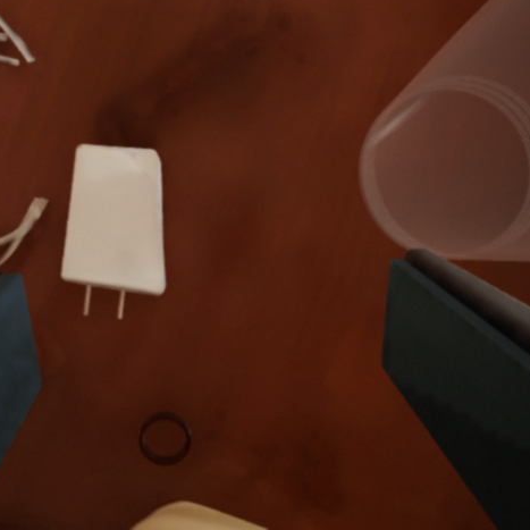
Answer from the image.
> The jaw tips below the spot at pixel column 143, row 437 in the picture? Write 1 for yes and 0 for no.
0.
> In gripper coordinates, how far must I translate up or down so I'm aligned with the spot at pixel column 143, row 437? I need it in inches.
Down by 3.8 inches.
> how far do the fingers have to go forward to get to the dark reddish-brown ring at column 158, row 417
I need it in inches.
3.4 inches.
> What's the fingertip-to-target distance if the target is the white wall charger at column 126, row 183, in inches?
4.1 inches.
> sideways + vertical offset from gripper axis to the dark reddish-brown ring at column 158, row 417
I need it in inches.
Left by 0.7 inches, down by 3.4 inches.
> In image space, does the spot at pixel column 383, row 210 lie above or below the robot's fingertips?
Above.
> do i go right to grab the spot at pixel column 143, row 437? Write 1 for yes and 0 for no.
0
